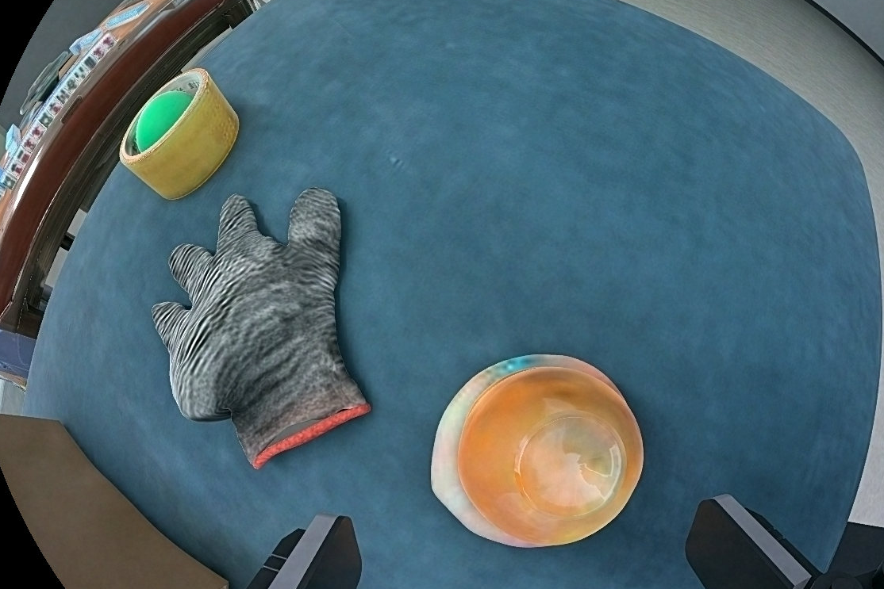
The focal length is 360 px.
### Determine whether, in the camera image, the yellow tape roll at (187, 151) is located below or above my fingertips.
above

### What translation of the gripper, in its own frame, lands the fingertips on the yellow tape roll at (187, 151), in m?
left by 0.210 m, up by 0.146 m, forward by 0.103 m

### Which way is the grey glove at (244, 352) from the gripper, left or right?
left

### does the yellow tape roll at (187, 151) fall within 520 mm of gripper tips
yes

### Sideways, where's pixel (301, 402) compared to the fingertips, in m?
left by 0.094 m

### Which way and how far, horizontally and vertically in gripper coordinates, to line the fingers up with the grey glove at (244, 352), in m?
left by 0.115 m, up by 0.030 m

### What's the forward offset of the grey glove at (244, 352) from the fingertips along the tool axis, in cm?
5.6 cm

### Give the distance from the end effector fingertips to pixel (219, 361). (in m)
0.136 m

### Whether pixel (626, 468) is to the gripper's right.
yes

